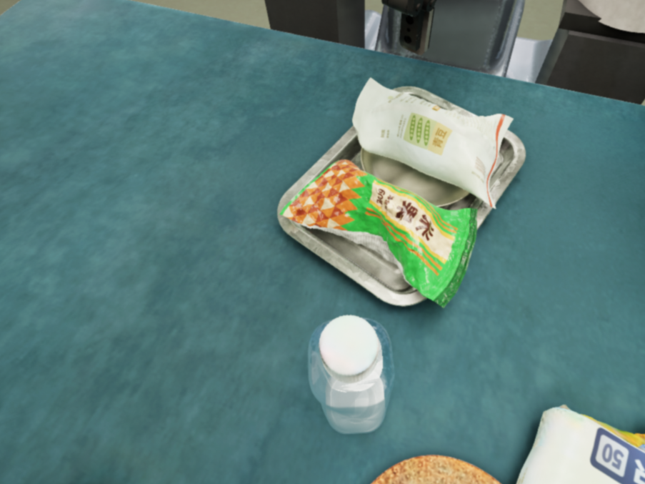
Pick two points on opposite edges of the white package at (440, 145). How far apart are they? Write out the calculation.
True span ≈ 15.5 cm
Opposite edges: (352, 121), (497, 161)
Span in pixels = √((497 − 352)² + (161 − 121)²) = 150 px
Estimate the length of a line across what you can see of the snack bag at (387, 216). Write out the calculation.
True span ≈ 17.3 cm
Opposite edges: (317, 176), (468, 263)
Span in pixels = √((468 − 317)² + (263 − 176)²) = 174 px
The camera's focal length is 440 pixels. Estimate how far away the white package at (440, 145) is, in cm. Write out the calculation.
Distance from the camera = focal length × true span / span in pixels = 440 × 15.5 / 150 = 45.5 cm
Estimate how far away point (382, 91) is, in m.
0.513
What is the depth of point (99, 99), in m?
0.590
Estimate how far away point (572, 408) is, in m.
0.356
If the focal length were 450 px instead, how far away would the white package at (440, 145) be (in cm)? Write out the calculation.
Distance from the camera = focal length × true span / span in pixels = 450 × 15.5 / 150 = 46.5 cm
